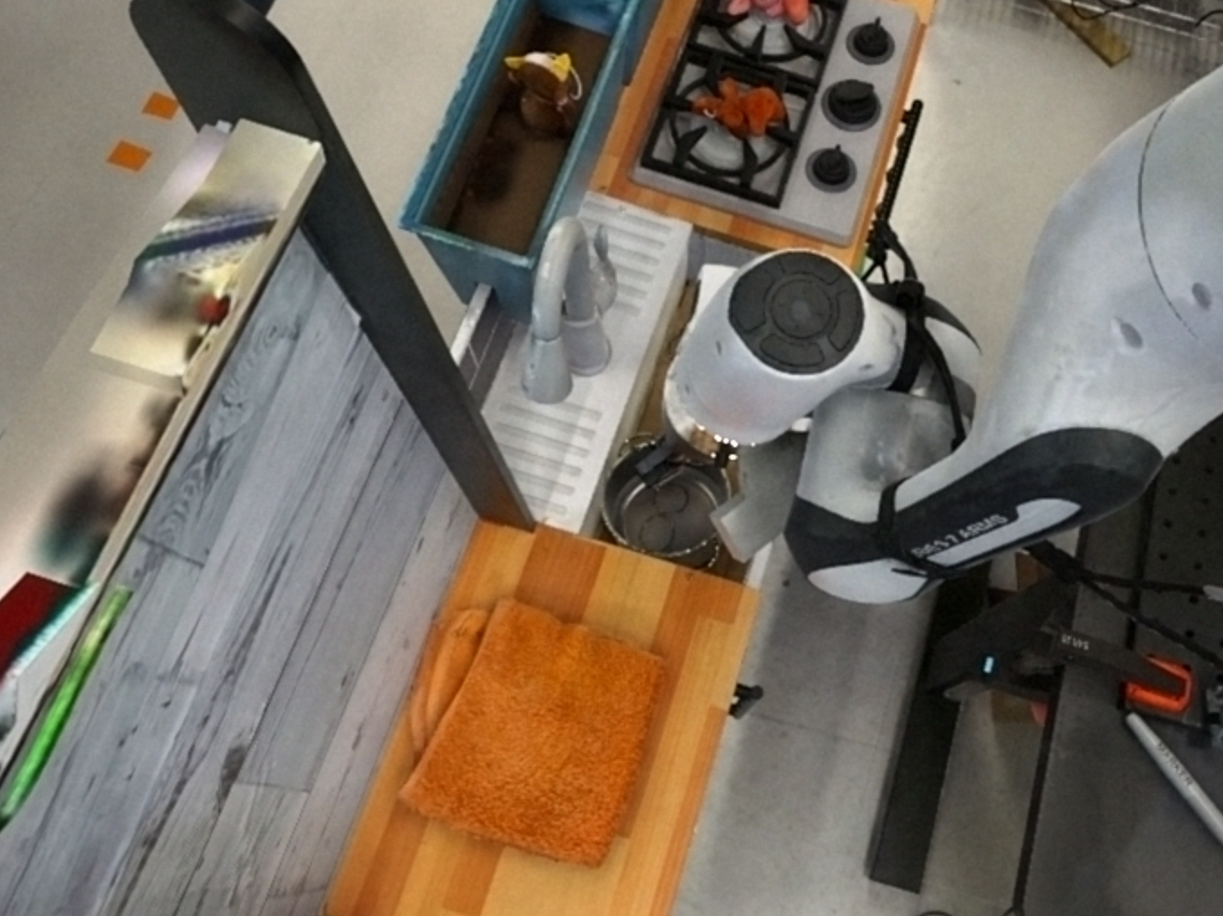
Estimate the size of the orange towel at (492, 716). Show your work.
True span ≈ 19.2 cm
Opposite edges: (411, 690), (640, 766)
Span in pixels = sqrt((640 - 411)^2 + (766 - 690)^2) = 241 px
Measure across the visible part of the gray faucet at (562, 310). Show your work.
True span ≈ 12.9 cm
Opposite edges: (548, 403), (577, 218)
Span in pixels = sqrt((577 - 548)^2 + (403 - 218)^2) = 187 px
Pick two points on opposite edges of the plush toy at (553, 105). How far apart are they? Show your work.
True span ≈ 6.5 cm
Opposite edges: (535, 54), (565, 138)
Span in pixels = sqrt((565 - 535)^2 + (138 - 54)^2) = 89 px
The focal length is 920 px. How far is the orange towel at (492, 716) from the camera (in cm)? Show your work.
Depth = focal length * true span / span in pixels = 920 * 19.2 / 241 = 73.3 cm
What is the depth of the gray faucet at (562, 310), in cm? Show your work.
Depth = focal length * true span / span in pixels = 920 * 12.9 / 187 = 63.5 cm
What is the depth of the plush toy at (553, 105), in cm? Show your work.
Depth = focal length * true span / span in pixels = 920 * 6.5 / 89 = 67.2 cm
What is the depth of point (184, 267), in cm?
30.5
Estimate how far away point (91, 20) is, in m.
1.542
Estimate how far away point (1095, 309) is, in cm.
33.6
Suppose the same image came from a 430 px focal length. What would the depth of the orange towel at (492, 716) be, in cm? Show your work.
Depth = focal length * true span / span in pixels = 430 * 19.2 / 241 = 34.3 cm
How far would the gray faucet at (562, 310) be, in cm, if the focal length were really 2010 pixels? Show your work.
Depth = focal length * true span / span in pixels = 2010 * 12.9 / 187 = 138.7 cm
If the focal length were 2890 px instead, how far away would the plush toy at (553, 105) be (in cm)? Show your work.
Depth = focal length * true span / span in pixels = 2890 * 6.5 / 89 = 211.1 cm
